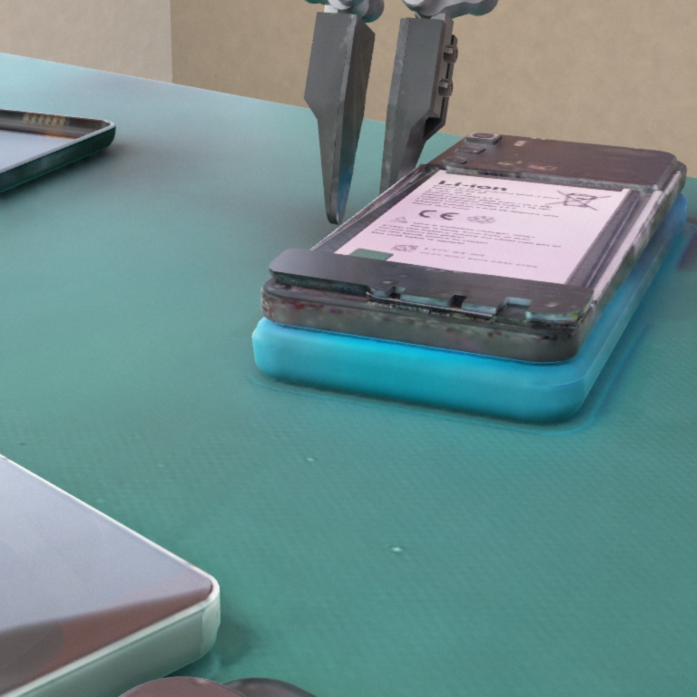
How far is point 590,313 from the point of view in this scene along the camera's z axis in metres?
0.316

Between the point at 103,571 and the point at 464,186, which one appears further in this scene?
the point at 464,186

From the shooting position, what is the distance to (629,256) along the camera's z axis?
1.165ft

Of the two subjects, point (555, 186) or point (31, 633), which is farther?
point (555, 186)

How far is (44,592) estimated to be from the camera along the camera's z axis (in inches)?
8.56

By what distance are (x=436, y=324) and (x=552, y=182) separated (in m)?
0.115

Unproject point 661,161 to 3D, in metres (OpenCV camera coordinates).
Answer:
(0.094, -0.056, 0.430)

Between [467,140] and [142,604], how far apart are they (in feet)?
0.870

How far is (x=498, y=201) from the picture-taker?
38.7 cm

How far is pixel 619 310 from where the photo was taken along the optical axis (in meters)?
0.343

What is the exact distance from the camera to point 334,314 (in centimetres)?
31.6

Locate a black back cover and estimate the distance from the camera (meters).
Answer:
(56, 142), 0.528 meters

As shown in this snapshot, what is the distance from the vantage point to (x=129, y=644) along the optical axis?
20.6cm

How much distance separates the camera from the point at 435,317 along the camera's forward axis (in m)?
0.309

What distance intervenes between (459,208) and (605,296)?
0.205ft

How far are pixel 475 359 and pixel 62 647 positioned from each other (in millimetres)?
130

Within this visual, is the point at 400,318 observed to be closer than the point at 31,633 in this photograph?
No

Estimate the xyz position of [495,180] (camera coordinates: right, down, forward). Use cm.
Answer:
(4.2, -4.8, 40.9)
